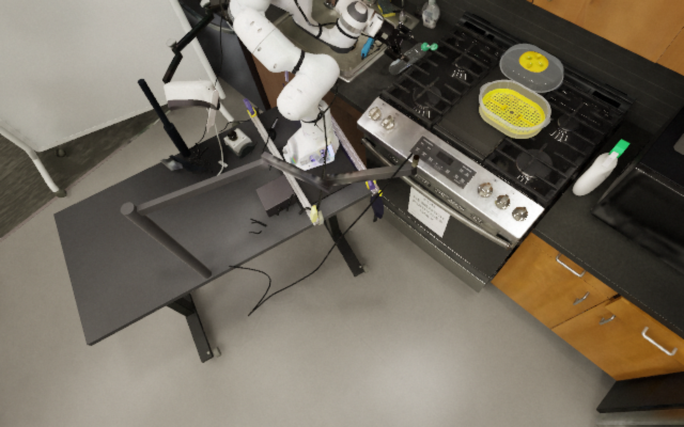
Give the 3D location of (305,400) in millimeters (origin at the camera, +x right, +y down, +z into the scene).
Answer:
(-183, 932, 2095)

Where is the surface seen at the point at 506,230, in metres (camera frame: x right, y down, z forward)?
(0.557, 0.056, 1.432)

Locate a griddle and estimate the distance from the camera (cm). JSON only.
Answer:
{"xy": [463, 116], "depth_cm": 158.2}

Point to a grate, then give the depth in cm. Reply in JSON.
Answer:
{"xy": [591, 144], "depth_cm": 147.7}

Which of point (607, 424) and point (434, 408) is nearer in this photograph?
point (607, 424)

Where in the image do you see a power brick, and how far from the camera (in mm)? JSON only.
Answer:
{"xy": [277, 196], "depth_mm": 1532}

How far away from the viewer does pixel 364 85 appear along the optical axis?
5.949ft

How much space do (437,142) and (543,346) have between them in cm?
125.4

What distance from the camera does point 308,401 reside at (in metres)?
2.091

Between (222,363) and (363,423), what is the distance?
78.4 cm

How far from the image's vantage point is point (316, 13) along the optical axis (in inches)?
84.54

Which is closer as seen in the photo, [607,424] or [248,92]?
[607,424]

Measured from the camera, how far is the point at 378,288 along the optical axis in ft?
7.562

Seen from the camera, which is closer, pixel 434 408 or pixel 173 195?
pixel 173 195

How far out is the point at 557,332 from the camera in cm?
200.1

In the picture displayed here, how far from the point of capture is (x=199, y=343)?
7.186 ft

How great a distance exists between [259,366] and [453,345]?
3.299 feet

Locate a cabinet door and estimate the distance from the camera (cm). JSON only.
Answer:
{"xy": [564, 290], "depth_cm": 168.3}

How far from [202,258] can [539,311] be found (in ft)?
5.020

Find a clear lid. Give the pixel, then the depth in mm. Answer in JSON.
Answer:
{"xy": [513, 61], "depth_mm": 1608}

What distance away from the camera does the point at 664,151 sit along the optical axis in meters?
1.207

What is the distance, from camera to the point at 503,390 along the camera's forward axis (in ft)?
6.679

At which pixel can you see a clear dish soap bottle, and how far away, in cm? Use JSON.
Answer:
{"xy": [416, 53], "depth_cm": 164.2}
